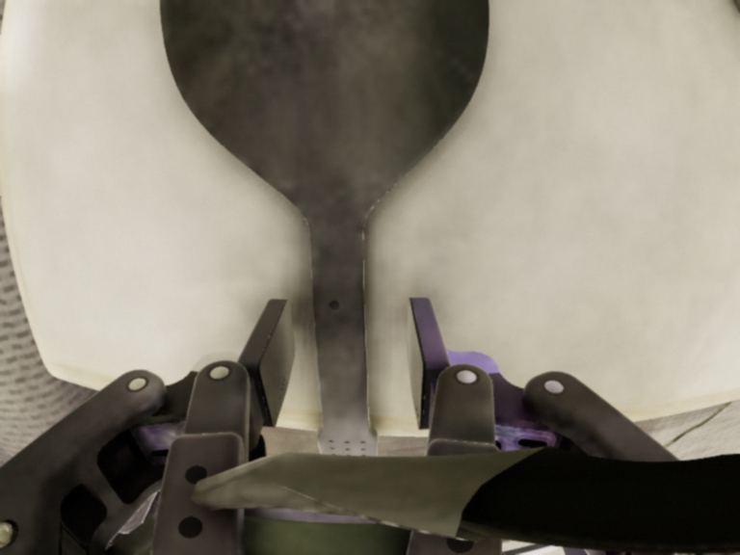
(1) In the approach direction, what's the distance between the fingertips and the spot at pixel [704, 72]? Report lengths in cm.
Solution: 0.5
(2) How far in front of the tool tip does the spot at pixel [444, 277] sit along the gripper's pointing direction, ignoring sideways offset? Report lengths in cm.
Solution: 0.6
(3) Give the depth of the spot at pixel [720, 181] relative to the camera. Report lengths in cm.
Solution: 10.1
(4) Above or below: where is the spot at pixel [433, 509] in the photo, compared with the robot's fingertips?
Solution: below
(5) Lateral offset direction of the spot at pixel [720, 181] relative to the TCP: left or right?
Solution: right
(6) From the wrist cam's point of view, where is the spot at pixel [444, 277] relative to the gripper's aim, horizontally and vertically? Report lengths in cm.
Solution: 3.1 to the right / 1.5 up
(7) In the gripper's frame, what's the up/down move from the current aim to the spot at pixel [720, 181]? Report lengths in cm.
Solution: 5.9 up
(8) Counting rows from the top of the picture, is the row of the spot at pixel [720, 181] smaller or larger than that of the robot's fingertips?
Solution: smaller
